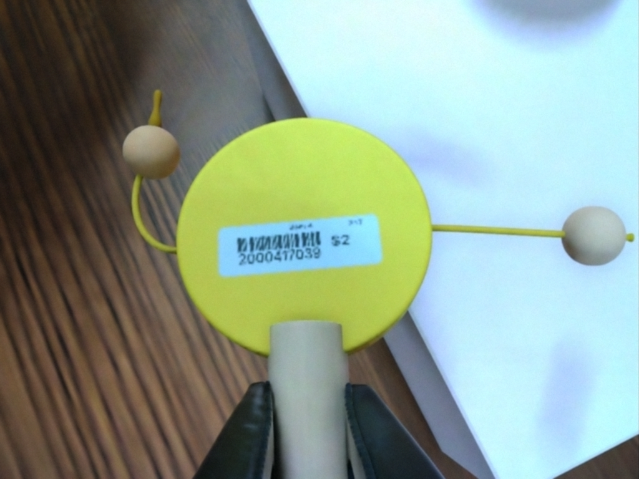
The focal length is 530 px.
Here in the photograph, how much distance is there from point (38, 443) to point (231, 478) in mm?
210

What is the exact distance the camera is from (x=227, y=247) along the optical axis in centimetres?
10.3

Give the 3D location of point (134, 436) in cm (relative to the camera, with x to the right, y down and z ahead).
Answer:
(-8.0, 8.5, 22.9)

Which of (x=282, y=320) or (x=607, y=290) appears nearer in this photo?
(x=282, y=320)

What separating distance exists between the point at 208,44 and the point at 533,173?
0.192m

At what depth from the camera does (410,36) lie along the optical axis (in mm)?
164

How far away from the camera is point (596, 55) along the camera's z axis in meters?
0.160

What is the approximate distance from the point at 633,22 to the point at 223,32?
0.192 m

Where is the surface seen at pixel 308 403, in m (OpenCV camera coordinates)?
(-0.002, 0.027, 0.089)

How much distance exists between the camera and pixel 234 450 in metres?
0.071

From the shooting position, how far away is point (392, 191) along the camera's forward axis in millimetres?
104

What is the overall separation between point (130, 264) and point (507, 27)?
187 mm

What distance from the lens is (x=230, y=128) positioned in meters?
0.264

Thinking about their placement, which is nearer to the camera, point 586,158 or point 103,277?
point 586,158

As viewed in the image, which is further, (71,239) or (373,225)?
(71,239)

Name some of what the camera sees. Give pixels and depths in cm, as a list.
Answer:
- yellow rattle drum (286, 242): 10.2 cm

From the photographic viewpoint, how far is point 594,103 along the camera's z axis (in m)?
0.156

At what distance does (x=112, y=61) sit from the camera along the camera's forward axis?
0.277 meters
